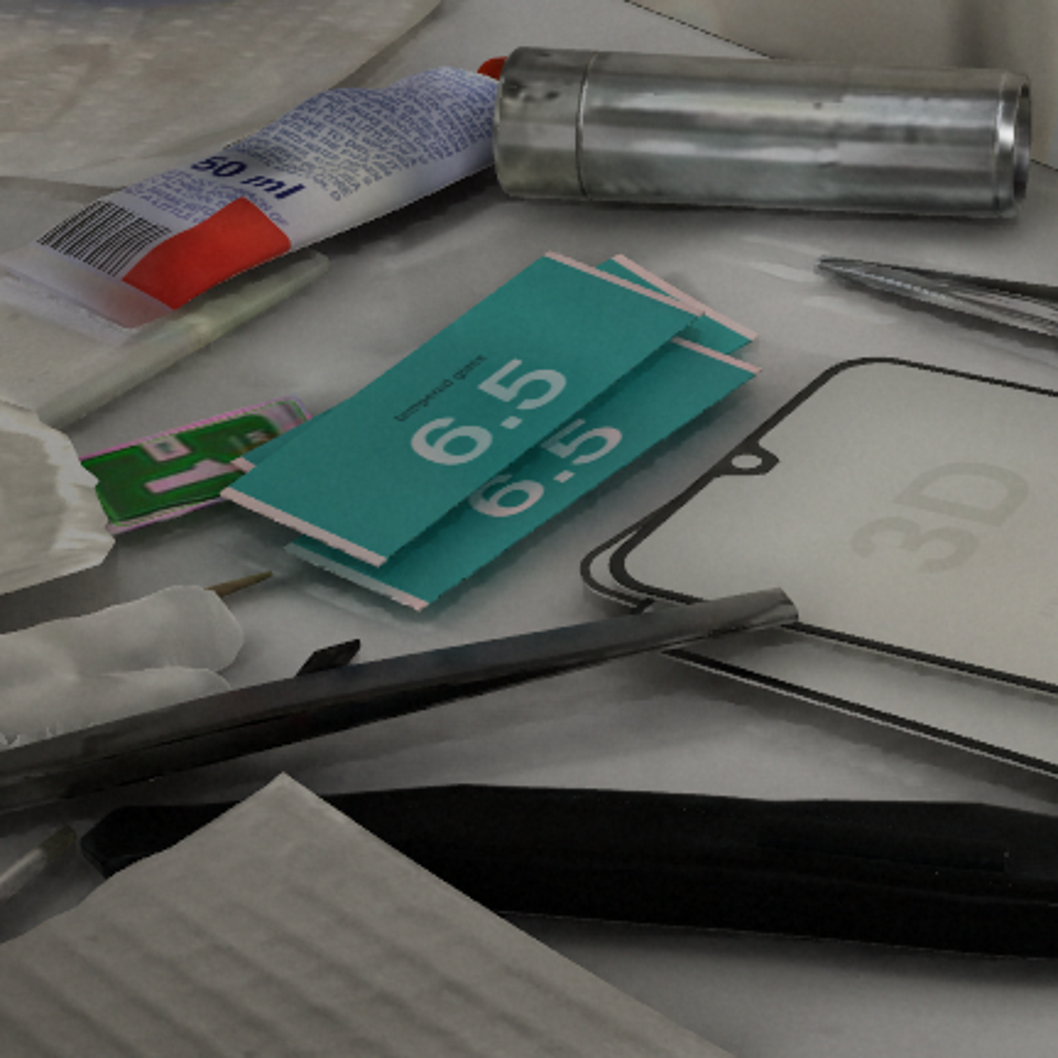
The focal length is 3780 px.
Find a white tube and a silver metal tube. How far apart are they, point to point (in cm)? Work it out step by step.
White tube: at (204, 224), depth: about 56.4 cm
Silver metal tube: at (586, 118), depth: about 58.2 cm
Offset across the image: about 5.8 cm
Depth offset = 58.2 - 56.4 = 1.8 cm
Distance = sqrt(offset across the image^2 + depth offset^2) = sqrt(5.8^2 + 1.8^2) = 6.1 cm
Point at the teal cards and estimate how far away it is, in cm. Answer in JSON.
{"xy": [461, 388], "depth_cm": 52.0}
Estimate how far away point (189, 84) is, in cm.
63.5
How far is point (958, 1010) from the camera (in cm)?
40.5
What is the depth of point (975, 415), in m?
0.51
